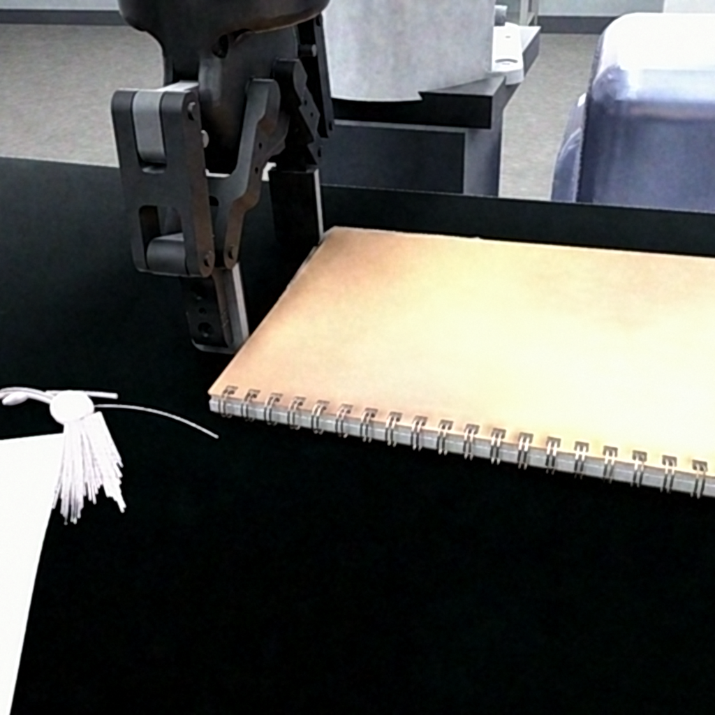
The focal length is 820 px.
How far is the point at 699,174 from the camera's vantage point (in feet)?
1.789

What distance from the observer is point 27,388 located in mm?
309

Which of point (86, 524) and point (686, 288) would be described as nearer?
point (86, 524)

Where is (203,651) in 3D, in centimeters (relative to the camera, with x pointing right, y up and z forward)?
(-3.9, -7.4, 20.7)

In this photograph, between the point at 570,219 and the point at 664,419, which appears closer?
the point at 664,419

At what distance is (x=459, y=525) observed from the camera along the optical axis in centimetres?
24.0

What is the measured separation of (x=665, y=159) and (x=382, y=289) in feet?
0.989

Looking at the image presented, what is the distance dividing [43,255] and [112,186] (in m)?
0.090

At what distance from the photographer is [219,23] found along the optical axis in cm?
26.0

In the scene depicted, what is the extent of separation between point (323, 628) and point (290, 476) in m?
0.060

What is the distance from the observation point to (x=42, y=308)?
36.0 cm

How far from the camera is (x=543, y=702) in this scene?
0.191 metres

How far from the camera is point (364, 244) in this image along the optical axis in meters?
0.378

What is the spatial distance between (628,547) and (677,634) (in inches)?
1.17

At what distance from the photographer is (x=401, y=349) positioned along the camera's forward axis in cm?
30.2

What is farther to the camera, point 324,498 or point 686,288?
point 686,288

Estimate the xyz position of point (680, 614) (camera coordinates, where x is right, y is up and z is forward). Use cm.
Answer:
(8.3, -6.6, 21.0)
